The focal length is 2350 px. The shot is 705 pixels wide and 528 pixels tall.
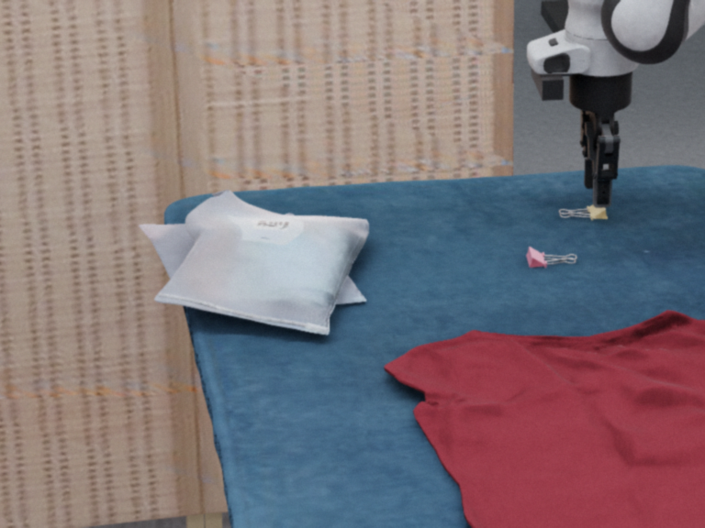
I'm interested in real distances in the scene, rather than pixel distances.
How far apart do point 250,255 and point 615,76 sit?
494 millimetres

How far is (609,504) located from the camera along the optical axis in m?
2.239

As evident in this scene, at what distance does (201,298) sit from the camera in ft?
8.511

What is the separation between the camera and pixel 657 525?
7.227 ft

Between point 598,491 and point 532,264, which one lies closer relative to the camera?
point 598,491

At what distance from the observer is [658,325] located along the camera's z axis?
256.9cm

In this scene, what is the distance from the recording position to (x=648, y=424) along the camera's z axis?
2377 millimetres

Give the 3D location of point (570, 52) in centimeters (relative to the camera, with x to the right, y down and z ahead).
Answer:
(25.6, -24.8, 275.8)

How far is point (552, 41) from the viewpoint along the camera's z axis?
2.786 meters

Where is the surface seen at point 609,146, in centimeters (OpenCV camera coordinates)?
(30.3, -13.9, 277.5)

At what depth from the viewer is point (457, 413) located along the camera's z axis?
2.380m

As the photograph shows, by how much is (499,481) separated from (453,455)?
2.62 inches

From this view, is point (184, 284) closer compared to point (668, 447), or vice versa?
point (668, 447)

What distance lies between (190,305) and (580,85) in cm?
55.5

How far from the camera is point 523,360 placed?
2500 millimetres

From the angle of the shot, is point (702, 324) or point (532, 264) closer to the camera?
point (702, 324)

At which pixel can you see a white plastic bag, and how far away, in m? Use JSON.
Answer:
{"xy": [282, 276], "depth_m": 2.617}

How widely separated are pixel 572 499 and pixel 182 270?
0.593 metres
